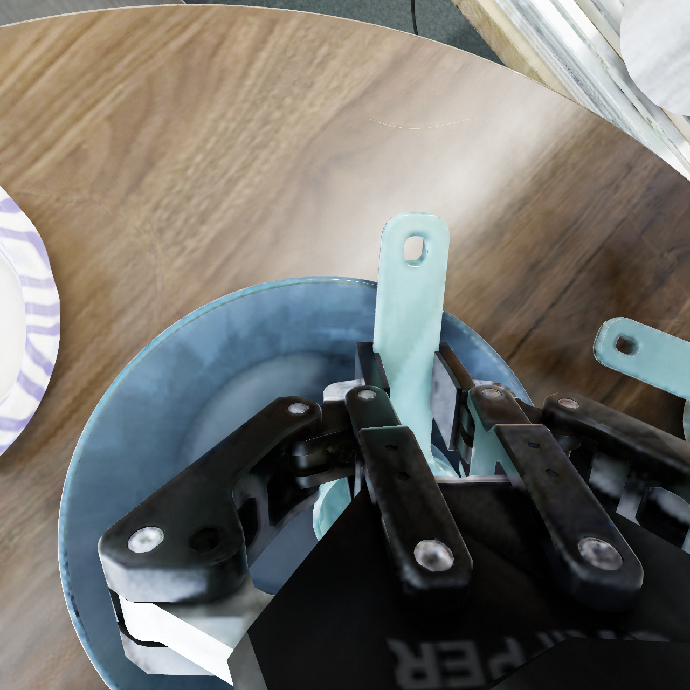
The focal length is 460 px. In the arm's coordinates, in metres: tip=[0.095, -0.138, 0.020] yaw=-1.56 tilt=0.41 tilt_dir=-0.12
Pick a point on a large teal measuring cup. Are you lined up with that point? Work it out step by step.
Large teal measuring cup: pixel (655, 352)
Where the gripper would land: (373, 364)
Error right in the picture ≈ 0.111 m
Error up in the picture ≈ 0.005 m
Picture right, in the arm's axes = (cos(yaw), sin(yaw)) = (cos(-1.56), sin(-1.56)) = (0.011, -1.000)
Picture up, in the arm's axes = (-sin(yaw), cos(yaw)) = (1.000, 0.011)
Move = error right · picture right + error up · picture up = 0.111 · (0.011, -1.000) + 0.005 · (1.000, 0.011) = (0.006, -0.111) m
Goal = tip + move = (0.095, -0.138) + (0.006, -0.111) = (0.101, -0.249) m
Distance to move = √(0.006² + (-0.111)²) = 0.111 m
Lined up (within 0.02 m)? 0.111 ≥ 0.02, so no
